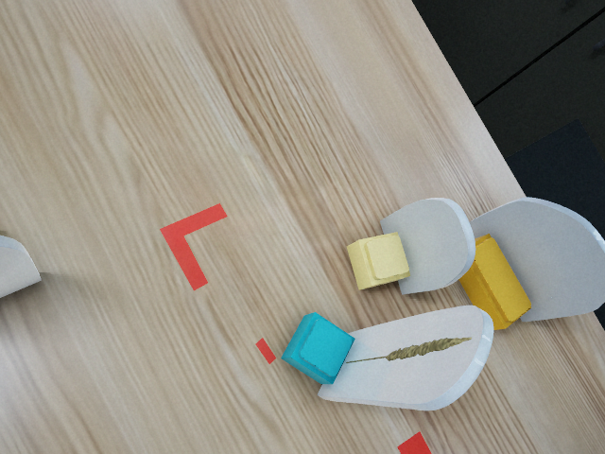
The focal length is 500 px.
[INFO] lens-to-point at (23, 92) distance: 30.6 cm
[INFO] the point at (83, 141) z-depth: 31.0 cm
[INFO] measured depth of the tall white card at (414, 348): 23.5 cm
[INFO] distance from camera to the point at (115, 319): 29.0 cm
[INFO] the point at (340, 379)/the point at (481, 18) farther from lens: the point at (481, 18)
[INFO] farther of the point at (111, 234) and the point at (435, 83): the point at (435, 83)
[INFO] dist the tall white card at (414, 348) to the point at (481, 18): 104.2 cm
